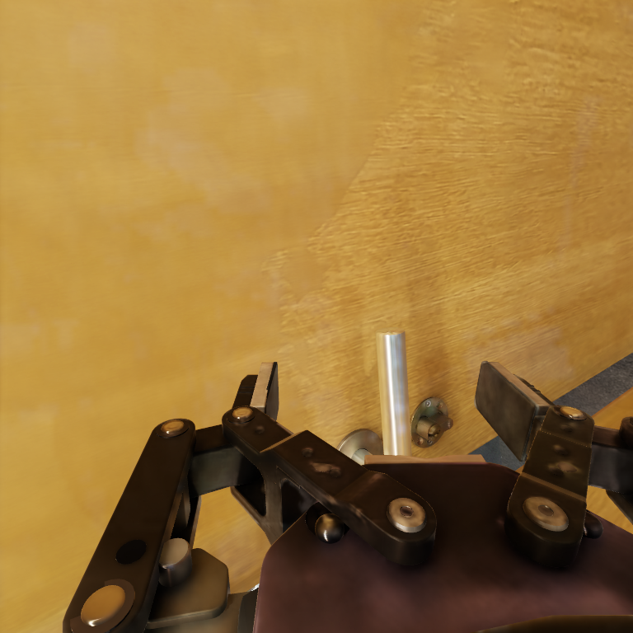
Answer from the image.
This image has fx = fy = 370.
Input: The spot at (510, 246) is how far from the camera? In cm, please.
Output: roughly 36 centimeters
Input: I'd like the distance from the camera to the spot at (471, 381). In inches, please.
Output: roughly 14 inches
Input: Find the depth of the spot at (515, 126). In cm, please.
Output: roughly 34 centimeters
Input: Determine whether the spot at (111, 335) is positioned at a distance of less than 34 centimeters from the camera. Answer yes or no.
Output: yes
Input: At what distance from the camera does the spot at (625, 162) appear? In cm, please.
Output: roughly 45 centimeters
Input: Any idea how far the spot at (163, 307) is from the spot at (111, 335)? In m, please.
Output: roughly 0.03 meters
